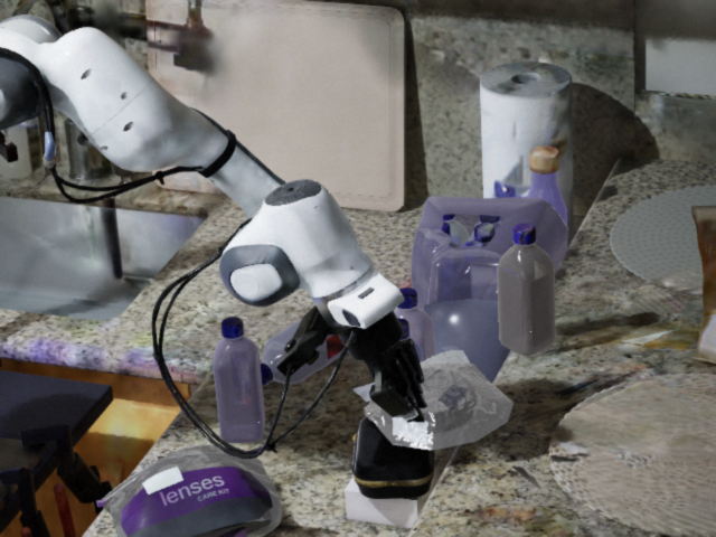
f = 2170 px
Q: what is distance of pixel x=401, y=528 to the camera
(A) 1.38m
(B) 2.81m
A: B
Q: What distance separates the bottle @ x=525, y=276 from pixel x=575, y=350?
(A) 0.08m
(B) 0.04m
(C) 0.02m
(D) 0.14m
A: D
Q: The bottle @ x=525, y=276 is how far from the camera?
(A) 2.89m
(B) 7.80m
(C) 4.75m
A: A
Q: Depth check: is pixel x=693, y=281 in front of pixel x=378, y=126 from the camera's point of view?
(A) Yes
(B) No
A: A
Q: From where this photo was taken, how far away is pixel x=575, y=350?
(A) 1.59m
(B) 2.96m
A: B
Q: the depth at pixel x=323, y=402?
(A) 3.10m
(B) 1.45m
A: A
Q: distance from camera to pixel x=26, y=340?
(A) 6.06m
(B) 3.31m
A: B
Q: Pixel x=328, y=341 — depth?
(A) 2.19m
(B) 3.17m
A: B
